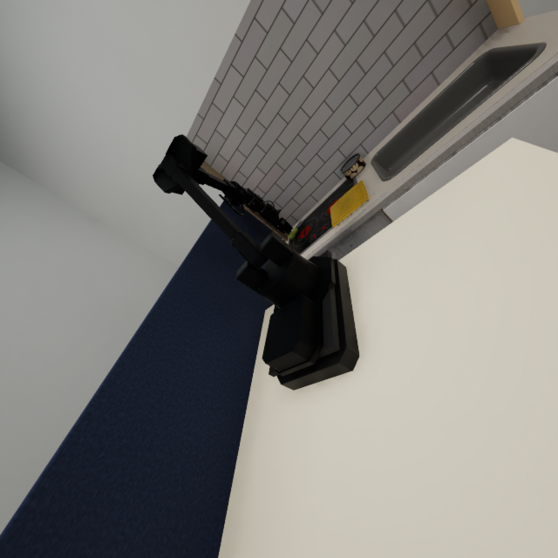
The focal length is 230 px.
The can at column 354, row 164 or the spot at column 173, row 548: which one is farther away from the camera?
the can at column 354, row 164
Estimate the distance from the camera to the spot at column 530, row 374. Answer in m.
approximately 0.181 metres
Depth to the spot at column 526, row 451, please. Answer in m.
approximately 0.163 metres
